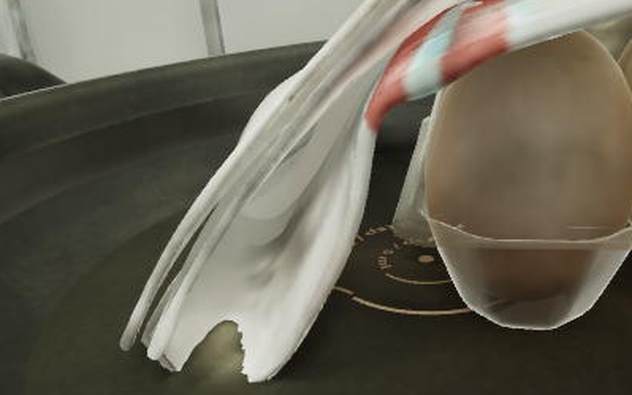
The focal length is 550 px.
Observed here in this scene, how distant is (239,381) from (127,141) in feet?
0.500

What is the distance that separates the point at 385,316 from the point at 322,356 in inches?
0.86

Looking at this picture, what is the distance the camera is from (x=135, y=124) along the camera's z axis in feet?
0.808

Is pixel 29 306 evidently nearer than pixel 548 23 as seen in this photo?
No

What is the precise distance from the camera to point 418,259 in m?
0.167

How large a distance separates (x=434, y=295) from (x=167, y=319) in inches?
2.80

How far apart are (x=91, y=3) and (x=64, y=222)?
22.02 inches

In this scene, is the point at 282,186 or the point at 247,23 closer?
the point at 282,186

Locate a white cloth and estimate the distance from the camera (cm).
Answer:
(282,226), 17.4 cm

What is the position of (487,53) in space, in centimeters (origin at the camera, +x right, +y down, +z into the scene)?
(2.4, -2.0, 7.9)

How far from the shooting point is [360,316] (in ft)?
0.462

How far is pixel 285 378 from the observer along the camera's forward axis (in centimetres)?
12.1

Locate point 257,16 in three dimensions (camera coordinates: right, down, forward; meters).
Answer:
(-0.058, -0.177, 0.546)

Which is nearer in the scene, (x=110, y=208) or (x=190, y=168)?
(x=110, y=208)

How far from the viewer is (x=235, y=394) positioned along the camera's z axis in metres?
0.117

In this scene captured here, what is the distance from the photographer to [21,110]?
20.5 cm

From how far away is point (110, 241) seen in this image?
205 mm

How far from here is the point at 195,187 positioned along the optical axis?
250 mm
